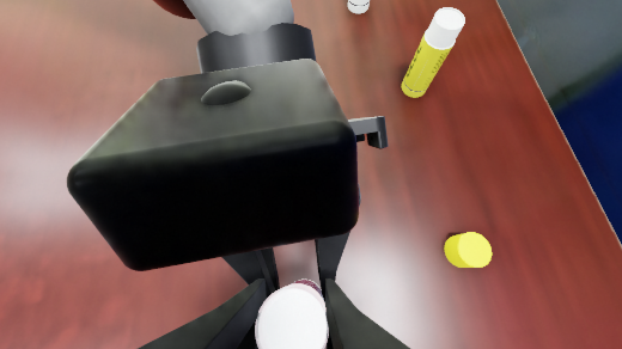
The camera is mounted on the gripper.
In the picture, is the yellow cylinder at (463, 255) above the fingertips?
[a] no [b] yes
b
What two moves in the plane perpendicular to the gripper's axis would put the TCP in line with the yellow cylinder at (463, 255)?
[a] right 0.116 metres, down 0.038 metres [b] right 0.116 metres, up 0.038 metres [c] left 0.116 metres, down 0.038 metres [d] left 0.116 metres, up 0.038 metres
a
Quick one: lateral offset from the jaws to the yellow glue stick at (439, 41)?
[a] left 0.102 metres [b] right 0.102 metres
b
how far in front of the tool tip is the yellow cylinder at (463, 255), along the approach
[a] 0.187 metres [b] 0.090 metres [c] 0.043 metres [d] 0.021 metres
b
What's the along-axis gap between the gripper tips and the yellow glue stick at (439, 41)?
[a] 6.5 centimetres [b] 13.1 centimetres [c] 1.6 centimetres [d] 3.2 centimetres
b
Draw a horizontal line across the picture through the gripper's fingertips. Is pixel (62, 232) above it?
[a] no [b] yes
b
